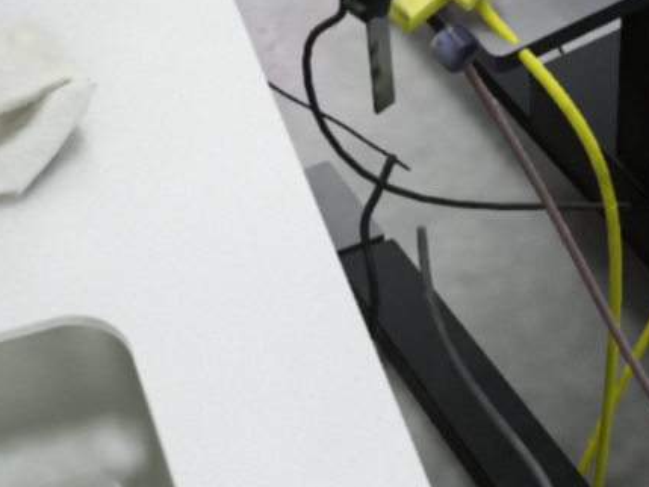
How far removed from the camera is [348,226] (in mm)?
2804

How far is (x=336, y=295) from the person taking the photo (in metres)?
1.67

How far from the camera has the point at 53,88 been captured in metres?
1.75

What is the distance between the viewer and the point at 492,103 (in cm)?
194.3

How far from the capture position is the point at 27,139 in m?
1.74

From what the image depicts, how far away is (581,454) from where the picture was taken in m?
2.63

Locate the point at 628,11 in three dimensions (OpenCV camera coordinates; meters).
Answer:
(0.239, -0.182, 1.970)

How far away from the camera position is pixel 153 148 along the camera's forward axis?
176.7cm

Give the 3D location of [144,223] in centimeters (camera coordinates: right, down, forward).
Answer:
(-12.2, -1.4, 172.1)

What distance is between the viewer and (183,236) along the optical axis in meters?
1.71

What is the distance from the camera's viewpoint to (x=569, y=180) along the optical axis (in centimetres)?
279.5
